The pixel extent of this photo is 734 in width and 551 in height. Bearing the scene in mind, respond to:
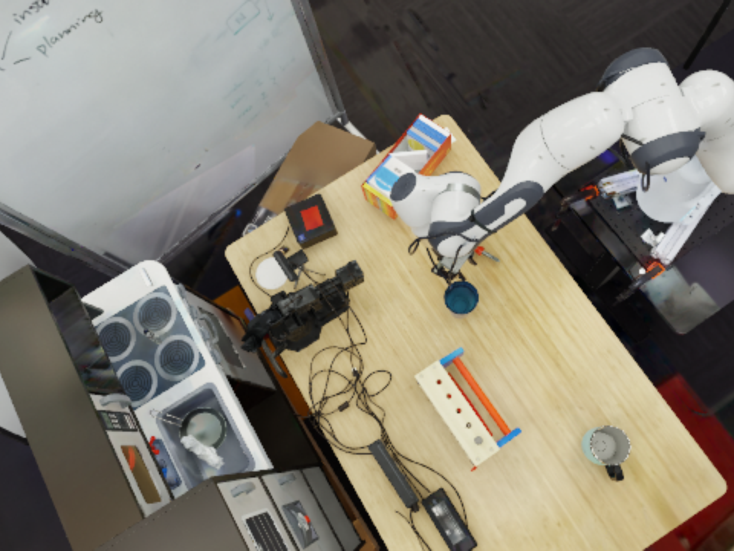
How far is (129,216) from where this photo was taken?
83.51 inches

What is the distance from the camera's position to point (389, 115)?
2743 millimetres

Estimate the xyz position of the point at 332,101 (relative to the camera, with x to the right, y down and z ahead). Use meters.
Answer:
(-0.131, -0.662, 2.419)

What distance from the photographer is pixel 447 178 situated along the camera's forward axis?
127.0 cm

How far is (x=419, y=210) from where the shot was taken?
50.79 inches

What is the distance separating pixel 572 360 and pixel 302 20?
1.283 m

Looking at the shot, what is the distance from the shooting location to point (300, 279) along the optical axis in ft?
5.719

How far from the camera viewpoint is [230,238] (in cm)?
267.6

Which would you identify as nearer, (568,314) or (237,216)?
(568,314)

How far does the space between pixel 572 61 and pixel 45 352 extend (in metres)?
2.343

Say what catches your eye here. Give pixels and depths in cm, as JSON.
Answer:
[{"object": "black box", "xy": [303, 219], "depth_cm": 173.4}, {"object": "black power adapter", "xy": [438, 508], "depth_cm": 151.9}]

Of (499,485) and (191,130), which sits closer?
(499,485)

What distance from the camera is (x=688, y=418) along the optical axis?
227.0 centimetres

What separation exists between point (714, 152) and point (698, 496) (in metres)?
0.819

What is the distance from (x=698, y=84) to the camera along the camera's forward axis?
104.2 centimetres

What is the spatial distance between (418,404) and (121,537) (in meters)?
0.740

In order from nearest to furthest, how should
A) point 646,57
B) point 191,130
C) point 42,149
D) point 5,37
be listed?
point 646,57 < point 5,37 < point 42,149 < point 191,130

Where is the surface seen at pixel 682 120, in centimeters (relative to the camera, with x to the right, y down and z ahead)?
(51.1, -25.1, 101.4)
